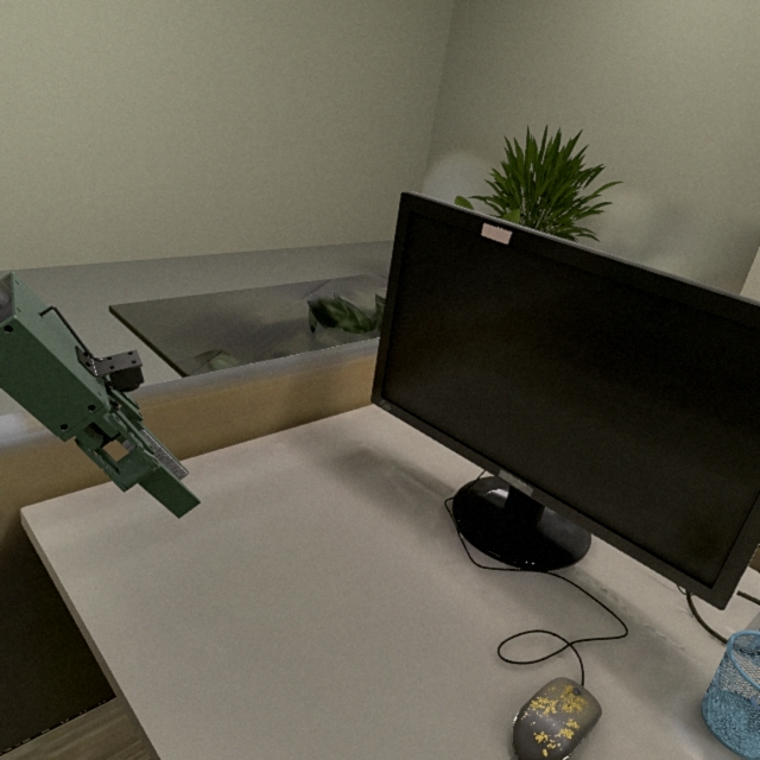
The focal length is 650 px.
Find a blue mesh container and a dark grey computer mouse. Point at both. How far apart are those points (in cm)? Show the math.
Blue mesh container: at (730, 734), depth ≈ 68.4 cm
Dark grey computer mouse: at (525, 739), depth ≈ 62.2 cm
Difference across the image ≈ 23.3 cm
Depth difference = 68.4 - 62.2 = 6.2 cm
Distance = sqrt(difference across the image^2 + depth difference^2) = sqrt(23.3^2 + 6.2^2) = 24.1 cm
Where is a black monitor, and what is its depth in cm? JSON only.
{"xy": [646, 352], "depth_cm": 72.3}
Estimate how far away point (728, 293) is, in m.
0.66
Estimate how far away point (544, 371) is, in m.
0.82
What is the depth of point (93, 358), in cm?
50.0
